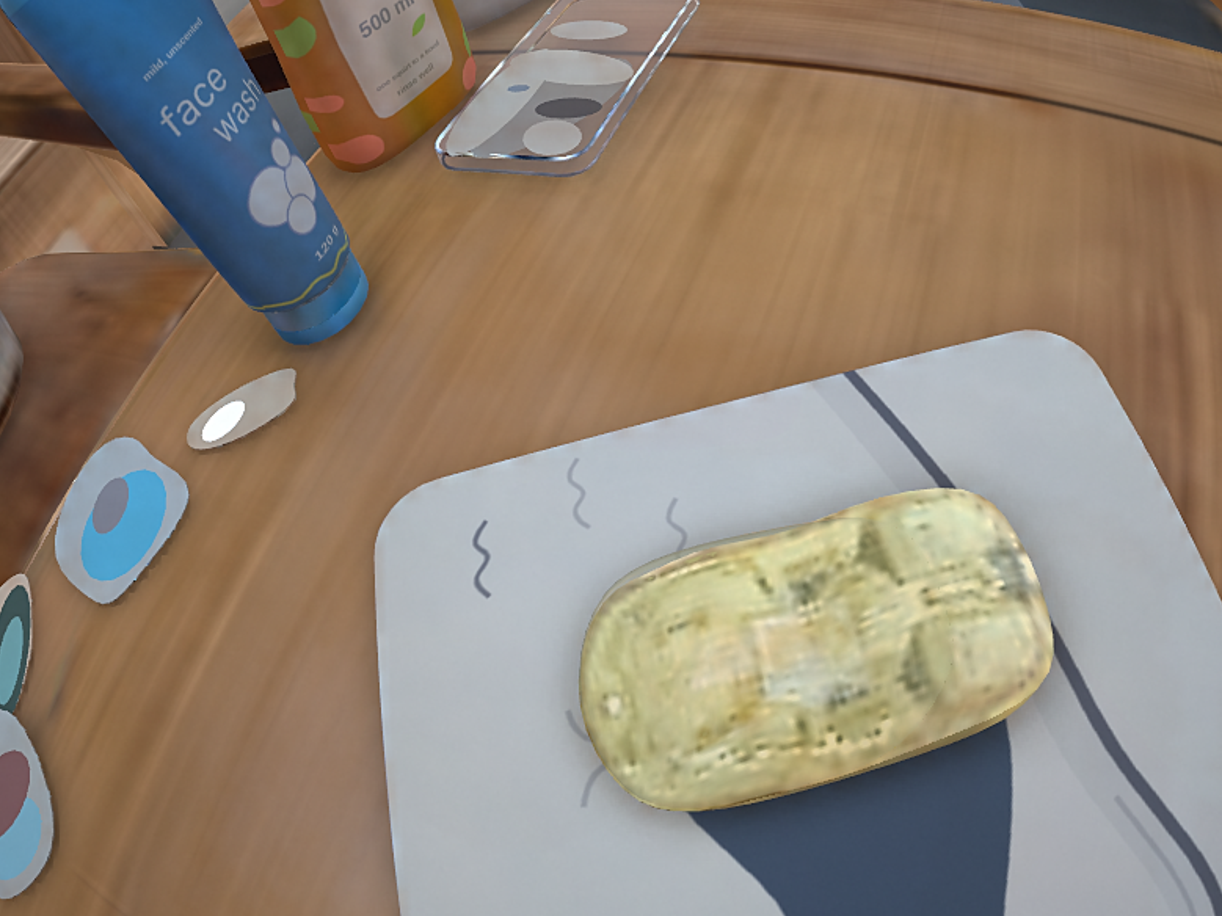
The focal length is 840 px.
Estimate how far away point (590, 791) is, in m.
0.180
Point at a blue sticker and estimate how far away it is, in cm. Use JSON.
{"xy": [132, 487], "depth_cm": 25.2}
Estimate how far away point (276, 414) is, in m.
0.256
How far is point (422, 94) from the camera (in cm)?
31.4
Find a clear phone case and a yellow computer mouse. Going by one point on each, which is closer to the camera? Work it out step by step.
Clear phone case: pixel (590, 72), depth ~ 31.6 cm
Yellow computer mouse: pixel (847, 668), depth ~ 15.8 cm
Compare the depths: 15.8 < 31.6
Answer: yellow computer mouse
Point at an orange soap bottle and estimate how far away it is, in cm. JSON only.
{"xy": [374, 29], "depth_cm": 27.8}
